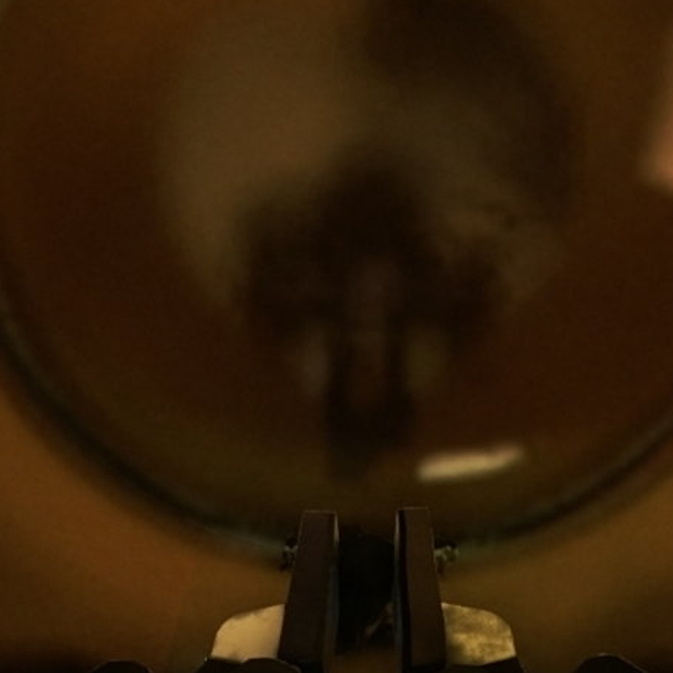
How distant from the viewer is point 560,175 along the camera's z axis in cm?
5.6

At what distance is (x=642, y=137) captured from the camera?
0.162ft

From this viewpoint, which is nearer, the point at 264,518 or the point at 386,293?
the point at 386,293

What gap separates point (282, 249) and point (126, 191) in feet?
0.108

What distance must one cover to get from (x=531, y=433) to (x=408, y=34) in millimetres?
90

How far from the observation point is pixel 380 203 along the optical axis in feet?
0.202

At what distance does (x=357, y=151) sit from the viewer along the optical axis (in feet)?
0.188

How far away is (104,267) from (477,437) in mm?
92

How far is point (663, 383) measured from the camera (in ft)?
0.255

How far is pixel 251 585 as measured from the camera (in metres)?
0.099

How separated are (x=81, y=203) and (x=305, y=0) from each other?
0.189ft

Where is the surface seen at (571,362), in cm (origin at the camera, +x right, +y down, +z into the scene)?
(5.1, 0.7, 7.5)

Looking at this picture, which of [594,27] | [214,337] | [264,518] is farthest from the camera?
[264,518]

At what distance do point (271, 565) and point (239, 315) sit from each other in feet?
0.264

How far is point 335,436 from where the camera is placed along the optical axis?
0.089m

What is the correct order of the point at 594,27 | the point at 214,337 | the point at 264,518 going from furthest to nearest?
the point at 264,518
the point at 214,337
the point at 594,27

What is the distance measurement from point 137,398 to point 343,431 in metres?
0.052

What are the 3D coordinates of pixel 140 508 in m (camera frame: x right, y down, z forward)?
(-0.058, 0.052, 0.099)

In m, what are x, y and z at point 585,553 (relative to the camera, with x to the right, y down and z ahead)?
(0.069, 0.065, 0.084)

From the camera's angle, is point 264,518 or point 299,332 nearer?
point 299,332

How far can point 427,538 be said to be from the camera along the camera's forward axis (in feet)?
0.226

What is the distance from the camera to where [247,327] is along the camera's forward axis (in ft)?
0.249

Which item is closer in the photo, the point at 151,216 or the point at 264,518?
the point at 151,216
